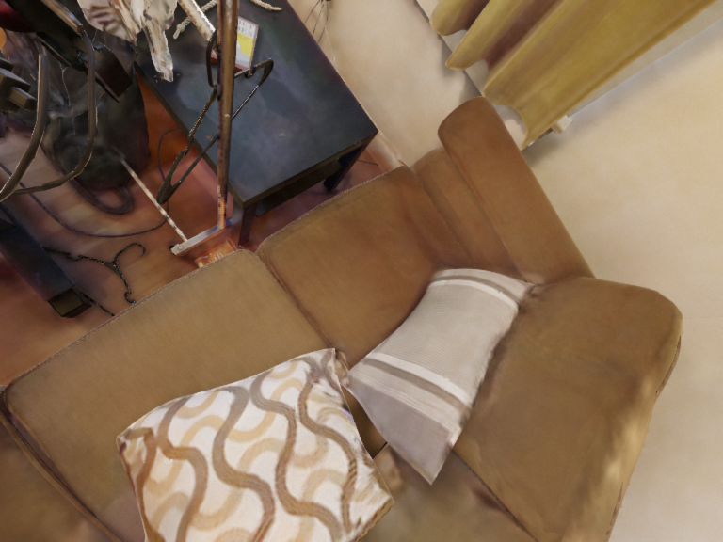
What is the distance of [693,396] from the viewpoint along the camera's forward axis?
2.894 feet

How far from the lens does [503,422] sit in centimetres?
68.2

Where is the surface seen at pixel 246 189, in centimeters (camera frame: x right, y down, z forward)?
(-31.7, -22.4, 82.5)

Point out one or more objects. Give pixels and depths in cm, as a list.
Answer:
- metallic clothes rack (228,39): 40.6 cm
- black coat hanger (168,193): 55.7 cm
- grey striped pillow (441,388): 66.9 cm

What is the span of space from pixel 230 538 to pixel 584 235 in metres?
1.405

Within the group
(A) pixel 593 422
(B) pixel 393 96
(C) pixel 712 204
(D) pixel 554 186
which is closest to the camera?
(A) pixel 593 422

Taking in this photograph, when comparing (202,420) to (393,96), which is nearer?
(202,420)

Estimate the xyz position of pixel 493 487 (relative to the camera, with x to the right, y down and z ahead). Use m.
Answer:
(0.281, 0.461, 0.637)

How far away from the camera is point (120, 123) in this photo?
90.7 centimetres

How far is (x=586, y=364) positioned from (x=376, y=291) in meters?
0.566

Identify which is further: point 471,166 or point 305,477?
point 471,166

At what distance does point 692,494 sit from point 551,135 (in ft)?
3.523

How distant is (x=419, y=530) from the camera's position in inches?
22.88

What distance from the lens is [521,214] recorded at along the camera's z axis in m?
0.924

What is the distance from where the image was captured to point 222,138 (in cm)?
60.5

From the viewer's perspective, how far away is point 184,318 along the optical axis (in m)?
0.702

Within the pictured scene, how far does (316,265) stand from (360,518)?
22.17 inches

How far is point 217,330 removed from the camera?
725 millimetres
